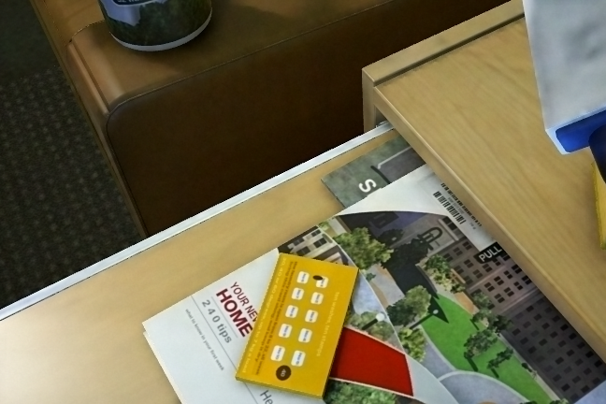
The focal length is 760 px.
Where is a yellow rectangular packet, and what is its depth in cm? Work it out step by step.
Pixel: (281, 338)
Endpoints: (259, 313), (340, 336)
Apparent span = √((340 - 259)² + (336 - 313)²) = 84 px
Physical span ≈ 5.2 cm
Distance = focal length × physical span / apparent span = 760 × 5.2 / 84 = 47.0 cm
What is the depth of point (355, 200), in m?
0.516
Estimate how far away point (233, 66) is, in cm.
61.3
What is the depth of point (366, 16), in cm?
64.8
